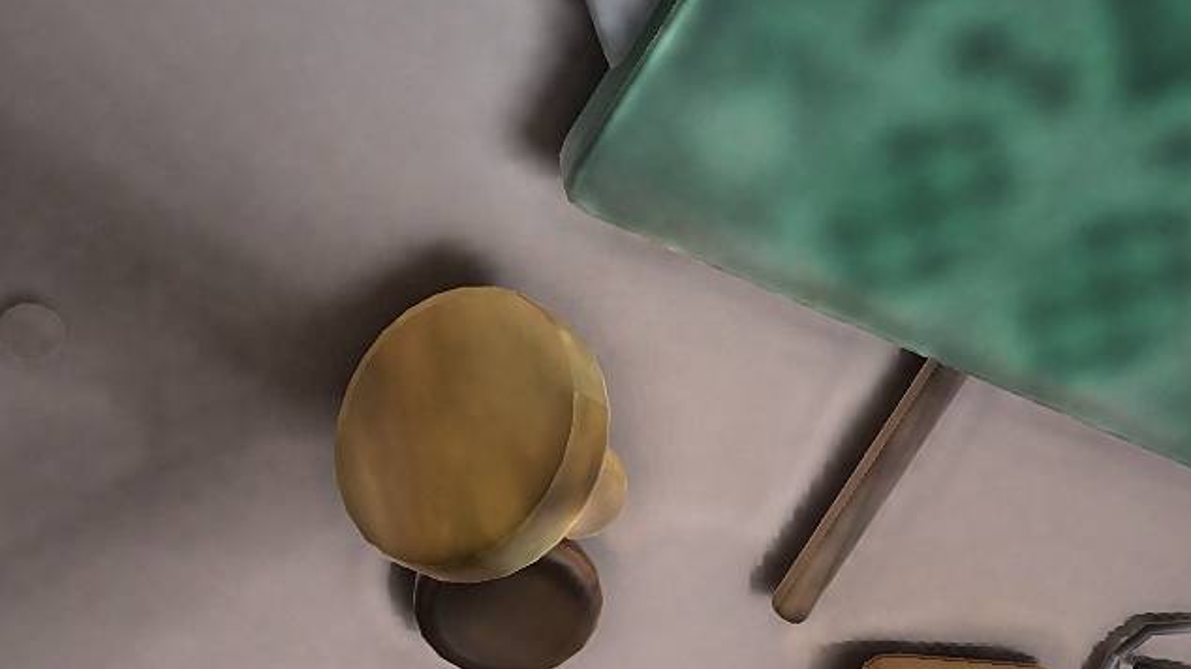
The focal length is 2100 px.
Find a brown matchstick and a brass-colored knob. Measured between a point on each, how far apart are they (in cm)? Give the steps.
Brown matchstick: pixel (818, 577), depth ≈ 14.0 cm
Brass-colored knob: pixel (489, 482), depth ≈ 12.1 cm
Offset in the image plane ≈ 2.4 cm
Depth offset = 14.0 − 12.1 = 1.9 cm
Straight-line distance = √(offset in the image plane² + depth offset²) = √(2.4² + 1.9²) = 3.1 cm
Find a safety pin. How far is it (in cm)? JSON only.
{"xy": [1135, 639], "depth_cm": 14.4}
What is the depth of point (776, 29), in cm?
11.7
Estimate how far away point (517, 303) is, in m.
0.125
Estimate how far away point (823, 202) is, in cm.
12.2
